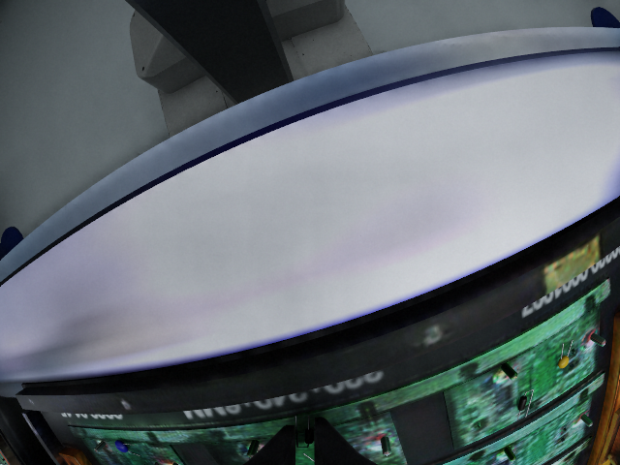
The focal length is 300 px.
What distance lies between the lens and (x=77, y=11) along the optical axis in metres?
0.859

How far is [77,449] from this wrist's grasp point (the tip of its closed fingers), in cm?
14.3

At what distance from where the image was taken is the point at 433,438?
0.078 metres

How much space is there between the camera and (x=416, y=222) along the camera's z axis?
6.7cm

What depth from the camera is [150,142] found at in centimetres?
87.7

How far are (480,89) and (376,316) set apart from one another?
0.220 feet

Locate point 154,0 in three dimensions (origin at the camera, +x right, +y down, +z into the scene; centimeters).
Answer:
(-14.7, -21.9, 19.1)

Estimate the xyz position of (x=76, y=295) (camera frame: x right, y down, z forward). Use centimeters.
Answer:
(-8.1, 2.2, 7.8)

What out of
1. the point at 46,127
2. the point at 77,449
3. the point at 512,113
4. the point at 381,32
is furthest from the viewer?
the point at 46,127

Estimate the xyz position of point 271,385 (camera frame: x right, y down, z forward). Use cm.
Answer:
(-1.0, 3.9, 6.9)

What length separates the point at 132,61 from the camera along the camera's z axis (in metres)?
0.858

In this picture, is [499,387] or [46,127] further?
[46,127]

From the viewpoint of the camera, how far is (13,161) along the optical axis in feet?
3.137

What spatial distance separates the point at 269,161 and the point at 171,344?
0.059 meters

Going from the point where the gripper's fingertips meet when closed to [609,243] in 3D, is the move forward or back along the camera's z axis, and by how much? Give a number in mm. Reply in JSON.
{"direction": "back", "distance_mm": 19}

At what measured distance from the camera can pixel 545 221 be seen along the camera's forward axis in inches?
2.50

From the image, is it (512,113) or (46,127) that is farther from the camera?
(46,127)

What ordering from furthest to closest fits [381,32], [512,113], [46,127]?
[46,127] → [381,32] → [512,113]

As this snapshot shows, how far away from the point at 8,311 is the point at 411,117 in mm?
182

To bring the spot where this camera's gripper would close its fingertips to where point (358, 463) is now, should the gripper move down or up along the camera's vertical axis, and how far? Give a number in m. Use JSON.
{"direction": "up", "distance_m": 0.023}

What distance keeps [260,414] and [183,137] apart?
0.243 meters

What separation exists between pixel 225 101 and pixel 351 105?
0.623 m

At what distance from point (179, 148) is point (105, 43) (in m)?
1.212

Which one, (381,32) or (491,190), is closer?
(491,190)

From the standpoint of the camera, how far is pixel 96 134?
35.22 inches

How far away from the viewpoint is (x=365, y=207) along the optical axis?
0.068 m

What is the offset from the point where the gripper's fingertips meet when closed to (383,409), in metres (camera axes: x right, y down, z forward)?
(0.024, -0.010, 0.000)
